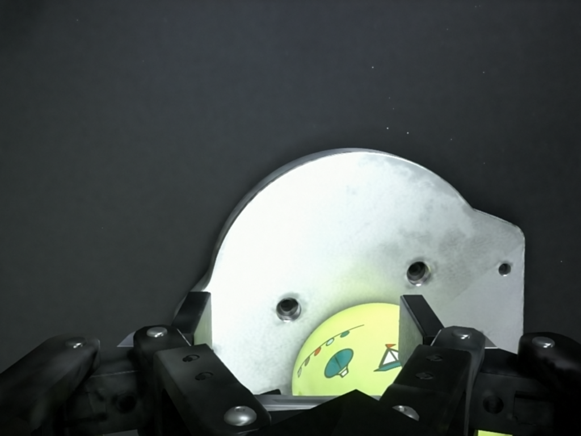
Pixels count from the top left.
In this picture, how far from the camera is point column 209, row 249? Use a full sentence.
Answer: From where the picture was taken, point column 209, row 249 is about 13.3 inches away.
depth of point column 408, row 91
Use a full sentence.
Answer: The camera is separated from point column 408, row 91 by 13.2 inches.
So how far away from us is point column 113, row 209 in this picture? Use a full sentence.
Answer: Seen from the camera, point column 113, row 209 lies at a depth of 12.9 inches.
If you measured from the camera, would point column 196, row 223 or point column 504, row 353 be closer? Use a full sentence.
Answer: Out of point column 196, row 223 and point column 504, row 353, closest to the camera is point column 504, row 353.
